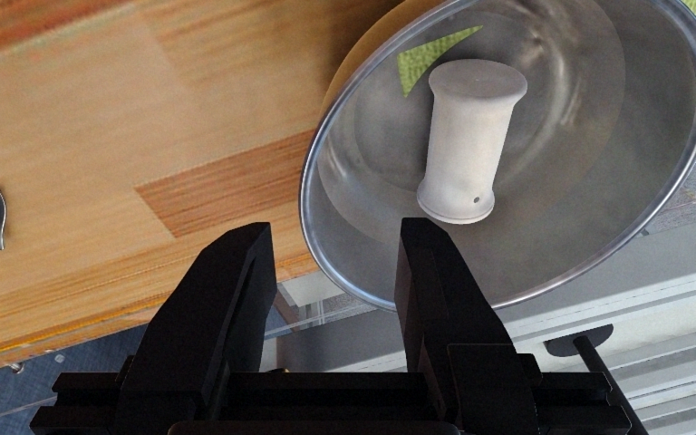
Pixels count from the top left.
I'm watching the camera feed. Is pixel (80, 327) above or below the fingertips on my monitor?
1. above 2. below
2. below
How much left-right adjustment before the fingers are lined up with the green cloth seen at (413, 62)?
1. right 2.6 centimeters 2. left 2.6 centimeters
1. right 2.6 centimeters
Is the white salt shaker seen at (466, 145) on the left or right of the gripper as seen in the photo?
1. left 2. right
2. right
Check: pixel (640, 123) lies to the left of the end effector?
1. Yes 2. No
2. No
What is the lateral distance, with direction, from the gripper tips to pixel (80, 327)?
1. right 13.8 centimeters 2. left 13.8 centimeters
2. left 13.8 centimeters
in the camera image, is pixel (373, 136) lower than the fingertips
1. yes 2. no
2. no
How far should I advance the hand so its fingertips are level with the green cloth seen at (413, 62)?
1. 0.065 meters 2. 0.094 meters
1. 0.065 meters
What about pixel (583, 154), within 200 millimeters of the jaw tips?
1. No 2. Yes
2. Yes
